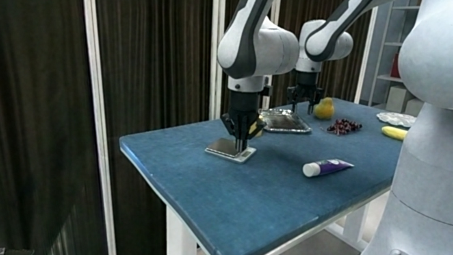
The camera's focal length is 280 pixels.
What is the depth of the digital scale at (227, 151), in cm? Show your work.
Actual span ≈ 12.5 cm
Edge pixels: (211, 144), (250, 156)
Span in pixels = √((250 - 211)² + (156 - 144)²) = 41 px
Distance from the camera = focal length × actual span / span in pixels = 280 × 12.5 / 41 = 85.4 cm
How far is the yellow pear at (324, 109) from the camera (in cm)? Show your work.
Actual span ≈ 8.4 cm
Edge pixels: (318, 117), (332, 101)
Span in pixels = √((332 - 318)² + (117 - 101)²) = 21 px
Distance from the camera = focal length × actual span / span in pixels = 280 × 8.4 / 21 = 112.0 cm
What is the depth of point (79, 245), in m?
1.041
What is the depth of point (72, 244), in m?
1.028
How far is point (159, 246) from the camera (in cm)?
127.4
